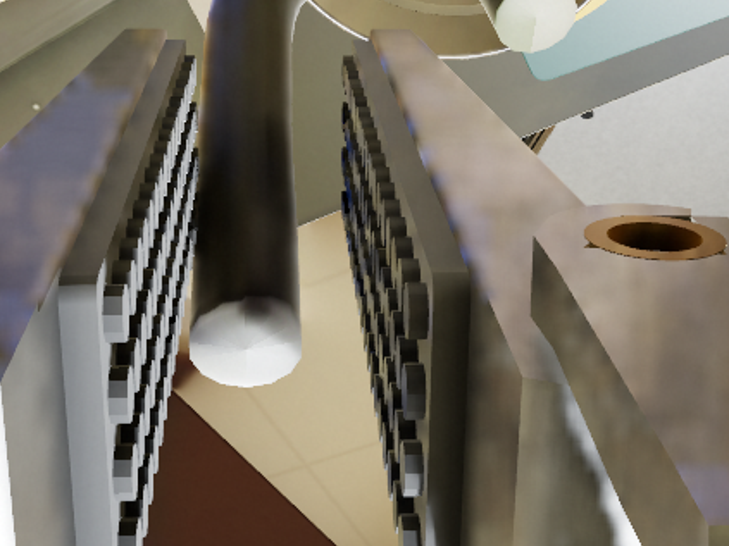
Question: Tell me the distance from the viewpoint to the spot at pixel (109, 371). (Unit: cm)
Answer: About 7.0 centimeters

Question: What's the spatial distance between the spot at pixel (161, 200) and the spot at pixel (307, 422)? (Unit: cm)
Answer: About 154.6 centimeters

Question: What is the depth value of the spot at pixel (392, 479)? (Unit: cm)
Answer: About 8.0 centimeters

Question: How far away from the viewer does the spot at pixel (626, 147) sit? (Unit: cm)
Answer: About 95.6 centimeters

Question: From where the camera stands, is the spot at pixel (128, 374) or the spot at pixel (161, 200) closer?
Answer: The spot at pixel (128, 374)

